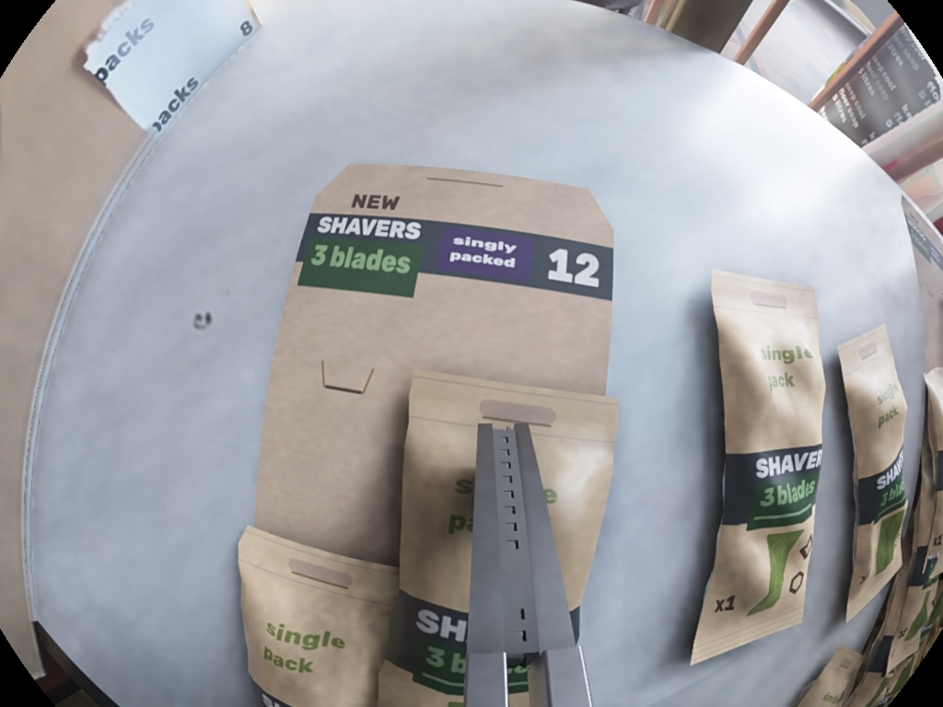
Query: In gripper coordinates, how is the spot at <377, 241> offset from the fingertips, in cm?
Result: 4.1 cm to the left, 3.6 cm up, 6.0 cm forward
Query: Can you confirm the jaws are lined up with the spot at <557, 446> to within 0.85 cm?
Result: no
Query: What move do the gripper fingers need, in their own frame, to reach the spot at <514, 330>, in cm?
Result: 0.6 cm to the right, 1.2 cm up, 3.9 cm forward
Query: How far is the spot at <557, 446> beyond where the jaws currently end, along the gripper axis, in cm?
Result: 1.0 cm
